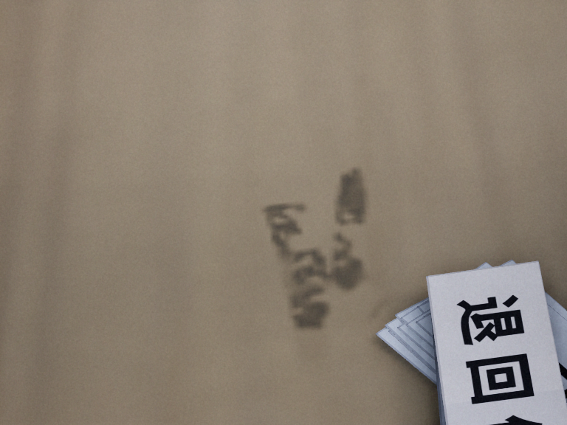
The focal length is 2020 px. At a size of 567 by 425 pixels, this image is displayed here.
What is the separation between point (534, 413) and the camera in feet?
1.625

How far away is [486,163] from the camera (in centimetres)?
57.9

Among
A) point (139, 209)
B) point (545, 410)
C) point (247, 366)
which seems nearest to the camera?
point (545, 410)

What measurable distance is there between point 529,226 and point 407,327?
0.167ft

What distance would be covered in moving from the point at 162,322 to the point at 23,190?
0.248ft

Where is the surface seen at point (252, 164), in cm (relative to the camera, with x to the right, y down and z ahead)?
(-0.9, -1.4, 59.4)

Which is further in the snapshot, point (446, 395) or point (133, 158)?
point (133, 158)

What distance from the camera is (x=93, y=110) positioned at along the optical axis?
624mm

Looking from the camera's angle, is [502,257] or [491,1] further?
[491,1]

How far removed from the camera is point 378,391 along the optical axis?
52.1 cm

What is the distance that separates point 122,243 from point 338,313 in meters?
0.072

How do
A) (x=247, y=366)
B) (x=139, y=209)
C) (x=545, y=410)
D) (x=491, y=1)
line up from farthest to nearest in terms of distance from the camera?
(x=491, y=1)
(x=139, y=209)
(x=247, y=366)
(x=545, y=410)

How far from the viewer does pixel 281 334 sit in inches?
21.30

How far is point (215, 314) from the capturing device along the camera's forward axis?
550 mm

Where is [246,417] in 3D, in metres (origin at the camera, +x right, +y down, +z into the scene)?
(-0.009, 0.053, 0.521)

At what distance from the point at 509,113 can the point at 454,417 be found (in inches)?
4.98

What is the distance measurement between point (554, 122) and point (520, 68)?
0.027 meters

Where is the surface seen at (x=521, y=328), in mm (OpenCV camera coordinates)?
(61, 30, 517)

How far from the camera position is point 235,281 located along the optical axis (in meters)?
0.559

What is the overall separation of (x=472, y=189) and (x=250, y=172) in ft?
0.218

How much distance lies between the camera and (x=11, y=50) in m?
0.653

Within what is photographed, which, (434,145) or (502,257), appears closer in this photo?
(502,257)

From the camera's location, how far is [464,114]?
0.596m
